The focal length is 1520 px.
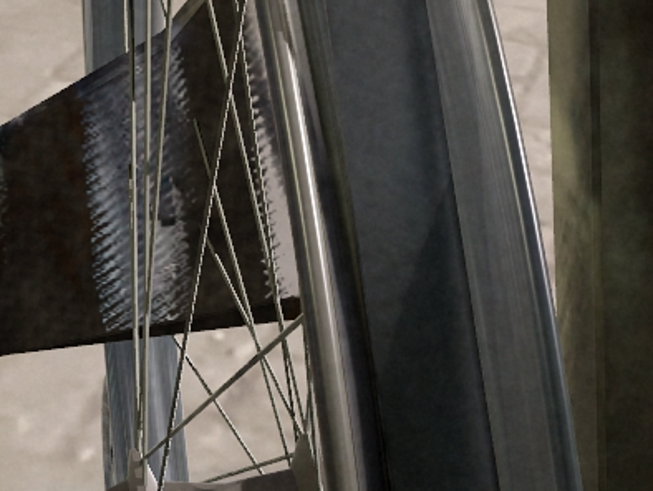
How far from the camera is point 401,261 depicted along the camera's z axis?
24.9 centimetres

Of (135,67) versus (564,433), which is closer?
(564,433)

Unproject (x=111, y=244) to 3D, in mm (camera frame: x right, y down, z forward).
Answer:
(-91, 0, 645)

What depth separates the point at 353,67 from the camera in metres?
0.253

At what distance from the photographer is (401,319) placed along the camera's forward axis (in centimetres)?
24.7

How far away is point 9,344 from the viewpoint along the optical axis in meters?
0.659

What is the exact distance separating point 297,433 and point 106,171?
150mm

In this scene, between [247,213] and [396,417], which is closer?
[396,417]

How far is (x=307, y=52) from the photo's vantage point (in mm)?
266

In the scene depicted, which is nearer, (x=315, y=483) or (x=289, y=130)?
(x=289, y=130)

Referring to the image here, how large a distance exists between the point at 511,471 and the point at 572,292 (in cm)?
10.9

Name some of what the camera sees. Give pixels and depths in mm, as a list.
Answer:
- pedal-powered wheeled machine (269,189): 651 mm

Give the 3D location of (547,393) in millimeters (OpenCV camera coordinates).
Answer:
(35, 24, 242)

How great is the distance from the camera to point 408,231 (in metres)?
0.250

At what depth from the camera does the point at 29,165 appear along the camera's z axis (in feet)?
2.018

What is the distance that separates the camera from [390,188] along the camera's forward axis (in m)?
0.250

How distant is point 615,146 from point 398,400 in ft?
0.343

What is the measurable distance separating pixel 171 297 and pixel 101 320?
3.2 cm
